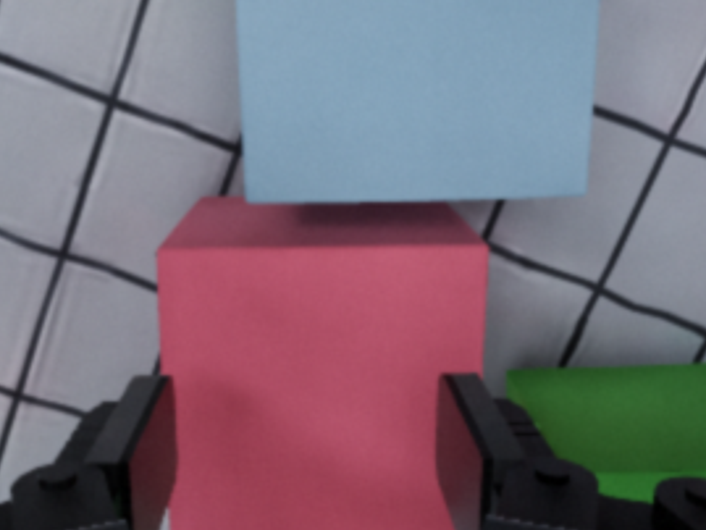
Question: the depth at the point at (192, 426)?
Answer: 18.1 cm

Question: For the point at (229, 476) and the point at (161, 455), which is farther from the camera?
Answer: the point at (229, 476)

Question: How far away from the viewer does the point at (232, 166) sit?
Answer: 23.6 cm

